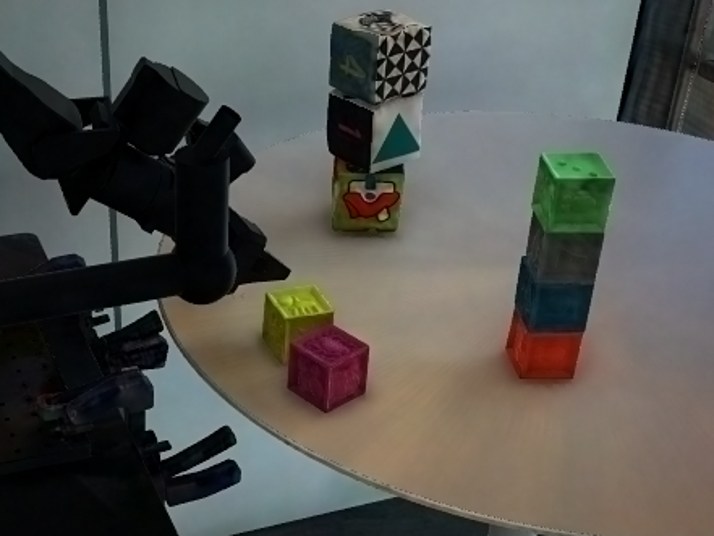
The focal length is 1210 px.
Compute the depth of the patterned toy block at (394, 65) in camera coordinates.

130.9cm

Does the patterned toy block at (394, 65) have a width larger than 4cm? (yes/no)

yes

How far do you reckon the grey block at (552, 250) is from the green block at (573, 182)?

7.0cm

